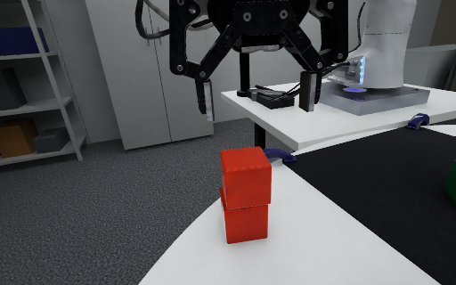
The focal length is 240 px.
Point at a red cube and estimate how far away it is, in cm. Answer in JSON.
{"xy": [248, 187], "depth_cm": 24.6}
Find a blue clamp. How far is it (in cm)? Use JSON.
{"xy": [415, 120], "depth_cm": 54.0}
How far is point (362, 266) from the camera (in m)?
0.240
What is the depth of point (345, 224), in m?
0.292
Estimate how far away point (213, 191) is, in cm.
167.3
